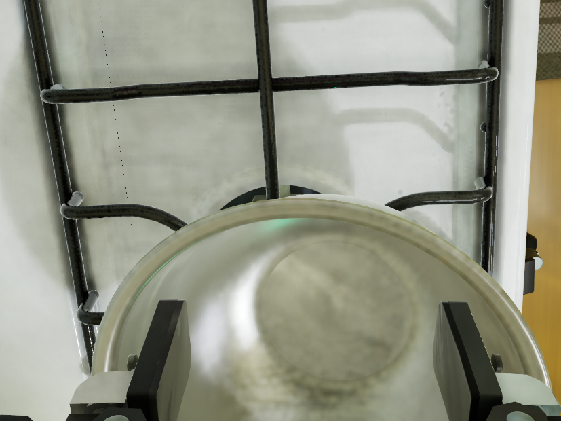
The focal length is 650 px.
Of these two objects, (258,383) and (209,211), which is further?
(209,211)

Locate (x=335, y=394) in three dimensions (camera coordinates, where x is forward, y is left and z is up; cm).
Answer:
(34.2, -2.9, -9.8)

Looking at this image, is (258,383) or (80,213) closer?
(80,213)

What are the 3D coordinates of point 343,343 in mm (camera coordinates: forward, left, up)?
(334, -33, -69)

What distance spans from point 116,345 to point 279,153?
0.150 m

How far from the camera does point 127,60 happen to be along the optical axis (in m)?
0.347

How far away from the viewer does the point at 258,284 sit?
1.087 feet

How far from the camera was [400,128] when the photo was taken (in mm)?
354

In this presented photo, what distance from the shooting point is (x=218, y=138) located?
0.359 metres

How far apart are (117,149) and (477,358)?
10.44 inches

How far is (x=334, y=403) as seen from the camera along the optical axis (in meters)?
0.341

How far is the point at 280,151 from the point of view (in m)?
0.360

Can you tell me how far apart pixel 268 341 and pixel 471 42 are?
0.615 feet

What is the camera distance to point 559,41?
118.9cm

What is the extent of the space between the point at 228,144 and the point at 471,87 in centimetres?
13.4

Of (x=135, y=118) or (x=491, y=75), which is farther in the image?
(x=135, y=118)

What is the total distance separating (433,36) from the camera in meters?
0.338
